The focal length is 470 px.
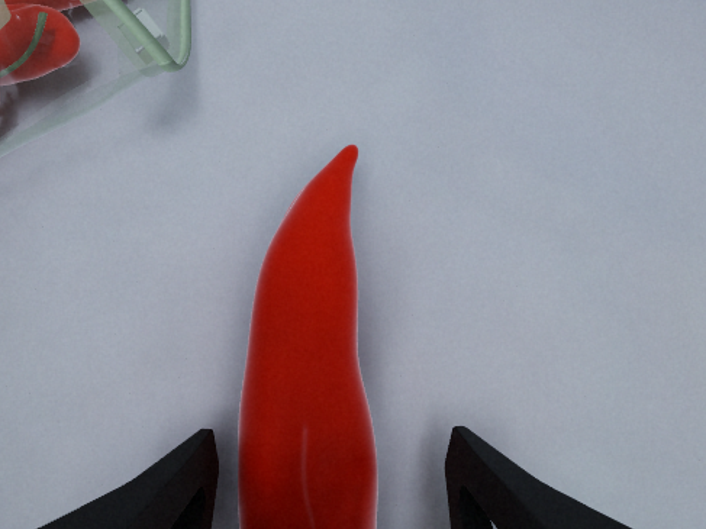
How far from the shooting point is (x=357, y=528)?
9.0 centimetres

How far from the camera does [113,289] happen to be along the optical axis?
14.7 cm

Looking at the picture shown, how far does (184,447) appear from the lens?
90mm

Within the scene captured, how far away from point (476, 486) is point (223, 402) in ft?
0.268

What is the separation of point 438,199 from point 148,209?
0.106m

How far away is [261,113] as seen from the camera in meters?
0.180

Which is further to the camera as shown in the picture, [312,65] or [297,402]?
[312,65]

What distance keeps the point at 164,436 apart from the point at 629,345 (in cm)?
16.2

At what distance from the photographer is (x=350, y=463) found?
0.093 metres

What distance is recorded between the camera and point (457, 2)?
0.220m

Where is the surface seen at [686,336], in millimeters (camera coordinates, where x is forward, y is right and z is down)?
(150, 132, 26)

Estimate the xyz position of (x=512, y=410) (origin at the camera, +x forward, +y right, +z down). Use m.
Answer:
(0.137, 0.051, 0.046)

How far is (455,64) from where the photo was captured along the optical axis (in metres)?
0.198

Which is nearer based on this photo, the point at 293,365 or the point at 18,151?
the point at 293,365

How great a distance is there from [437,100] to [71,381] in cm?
17.7

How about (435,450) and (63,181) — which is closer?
(435,450)

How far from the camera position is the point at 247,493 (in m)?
0.091

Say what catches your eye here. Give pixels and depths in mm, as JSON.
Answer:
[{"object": "red pepper", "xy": [310, 429], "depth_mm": 93}]
